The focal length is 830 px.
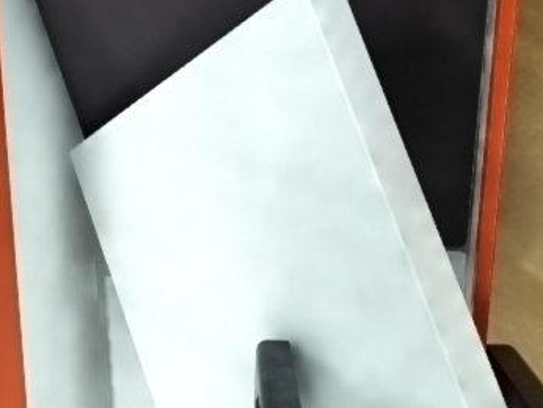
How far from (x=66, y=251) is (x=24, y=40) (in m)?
0.057

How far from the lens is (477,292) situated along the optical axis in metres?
0.149

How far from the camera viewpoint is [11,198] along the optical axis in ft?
0.607

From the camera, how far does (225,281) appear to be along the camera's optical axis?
173mm

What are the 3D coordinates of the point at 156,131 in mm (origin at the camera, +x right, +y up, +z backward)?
(-25, 16, -181)

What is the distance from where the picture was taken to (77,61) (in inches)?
7.76

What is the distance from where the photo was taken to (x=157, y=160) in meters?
0.183

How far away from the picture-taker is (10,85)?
181mm

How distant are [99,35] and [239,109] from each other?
0.162 ft

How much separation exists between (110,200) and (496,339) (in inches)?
4.83

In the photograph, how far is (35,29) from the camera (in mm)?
190

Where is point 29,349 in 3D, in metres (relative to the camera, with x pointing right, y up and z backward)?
(-0.058, -0.035, -0.197)

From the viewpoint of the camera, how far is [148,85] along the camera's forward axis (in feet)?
0.658

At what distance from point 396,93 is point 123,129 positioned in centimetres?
6.4
